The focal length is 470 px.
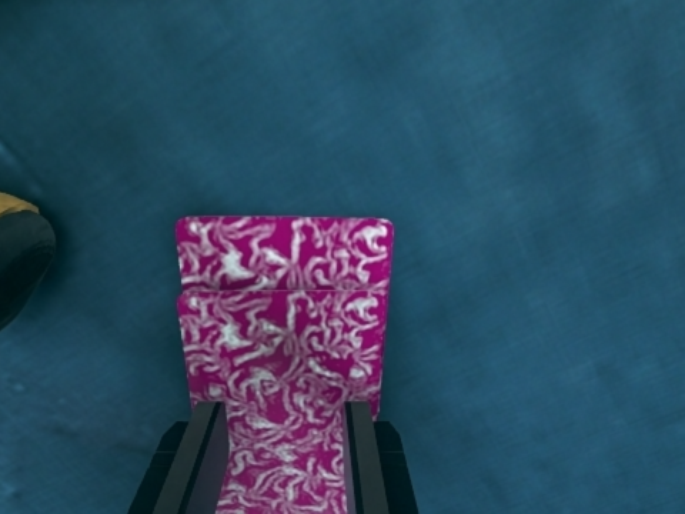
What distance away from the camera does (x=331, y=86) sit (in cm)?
11.1

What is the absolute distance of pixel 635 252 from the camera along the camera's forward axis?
0.132 m

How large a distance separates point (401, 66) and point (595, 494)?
0.523ft

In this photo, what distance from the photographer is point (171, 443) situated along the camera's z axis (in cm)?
11.5

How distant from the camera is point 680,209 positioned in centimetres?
12.8

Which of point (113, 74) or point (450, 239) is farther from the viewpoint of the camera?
point (450, 239)

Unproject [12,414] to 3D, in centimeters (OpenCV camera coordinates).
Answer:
(-10.5, 5.0, 14.4)

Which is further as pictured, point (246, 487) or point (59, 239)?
point (246, 487)

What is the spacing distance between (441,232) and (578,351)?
0.059 metres

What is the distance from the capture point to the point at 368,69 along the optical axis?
0.110m

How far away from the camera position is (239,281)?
128 mm

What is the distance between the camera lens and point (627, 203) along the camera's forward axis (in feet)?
0.415

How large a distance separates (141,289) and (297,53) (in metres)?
0.075

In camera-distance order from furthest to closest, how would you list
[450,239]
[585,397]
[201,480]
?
[585,397], [450,239], [201,480]

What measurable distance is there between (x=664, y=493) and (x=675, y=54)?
0.146m

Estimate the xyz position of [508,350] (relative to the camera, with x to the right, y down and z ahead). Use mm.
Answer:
(50, 28, 143)

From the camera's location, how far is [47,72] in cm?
10.6
